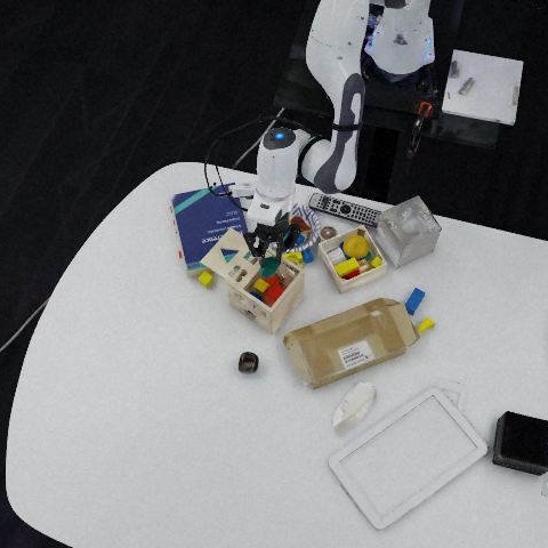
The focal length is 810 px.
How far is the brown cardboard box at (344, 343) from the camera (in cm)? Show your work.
True span ≈ 31.3 cm
Edges: (293, 364), (409, 317)
Span in pixels = √((409 − 293)² + (364 − 317)²) = 125 px
Distance = focal length × true span ÷ span in pixels = 810 × 31.3 ÷ 125 = 202.8 cm
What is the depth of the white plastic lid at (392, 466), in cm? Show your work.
True span ≈ 34.1 cm
Edges: (349, 498), (464, 415)
Span in pixels = √((464 − 349)² + (498 − 415)²) = 142 px
Distance = focal length × true span ÷ span in pixels = 810 × 34.1 ÷ 142 = 194.5 cm
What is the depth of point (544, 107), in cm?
326.2
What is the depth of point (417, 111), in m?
2.168
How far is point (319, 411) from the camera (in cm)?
197.2
